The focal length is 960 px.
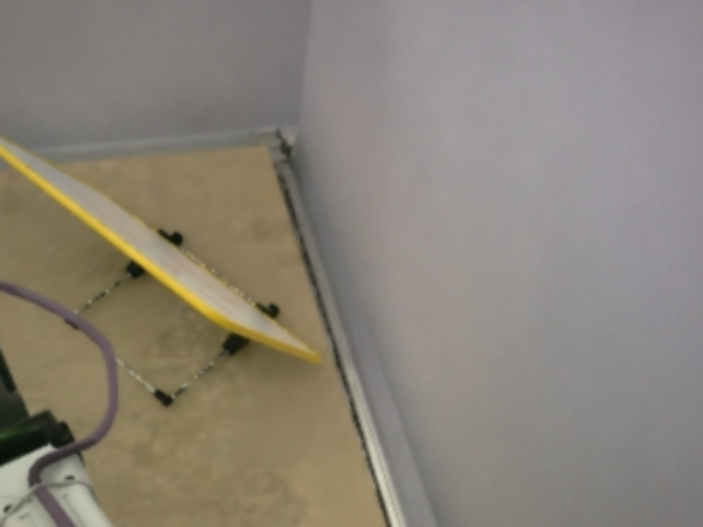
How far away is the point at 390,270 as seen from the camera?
98.6 cm

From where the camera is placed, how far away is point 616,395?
0.582m

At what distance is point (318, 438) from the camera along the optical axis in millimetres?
970

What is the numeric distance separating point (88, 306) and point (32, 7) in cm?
34.4

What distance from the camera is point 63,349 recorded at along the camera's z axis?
998 mm

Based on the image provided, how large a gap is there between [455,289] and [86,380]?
40.8 cm

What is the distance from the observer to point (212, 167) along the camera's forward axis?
1.205 metres

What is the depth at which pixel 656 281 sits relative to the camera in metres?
0.526

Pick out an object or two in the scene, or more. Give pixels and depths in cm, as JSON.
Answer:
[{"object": "whiteboard", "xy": [231, 322], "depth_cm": 75.8}]

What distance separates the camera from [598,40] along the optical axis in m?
0.550

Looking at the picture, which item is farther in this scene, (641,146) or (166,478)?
(166,478)

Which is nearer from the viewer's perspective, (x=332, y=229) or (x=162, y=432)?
(x=162, y=432)

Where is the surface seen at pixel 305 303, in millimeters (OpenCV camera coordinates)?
(-52, 46, 1081)

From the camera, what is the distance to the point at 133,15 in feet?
3.618

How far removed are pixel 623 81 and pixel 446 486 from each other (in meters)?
0.487

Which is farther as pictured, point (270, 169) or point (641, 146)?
point (270, 169)

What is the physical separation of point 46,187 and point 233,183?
398mm

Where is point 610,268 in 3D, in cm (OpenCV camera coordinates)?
(15.2, 0.3, 57.0)
